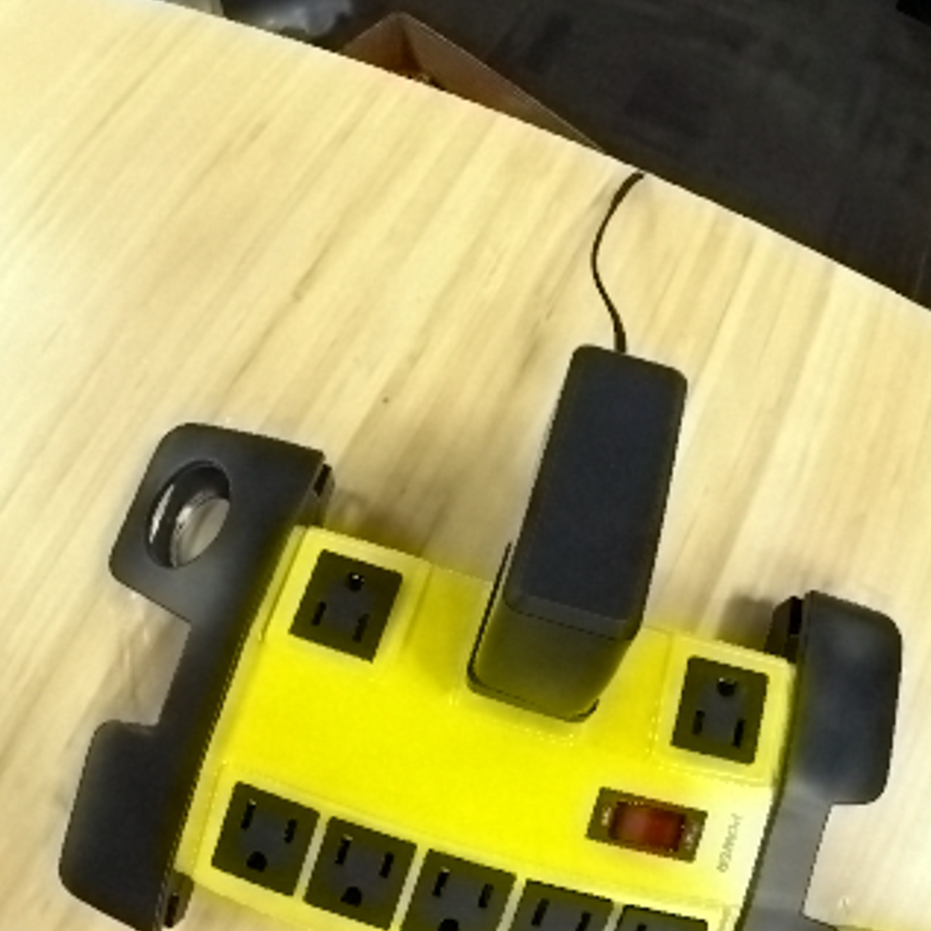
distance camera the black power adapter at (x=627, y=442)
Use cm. Somewhere near 19.2cm.
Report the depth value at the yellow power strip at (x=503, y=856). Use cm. About 21.2cm.
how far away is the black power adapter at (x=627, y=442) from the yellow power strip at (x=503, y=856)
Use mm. Around 119mm.
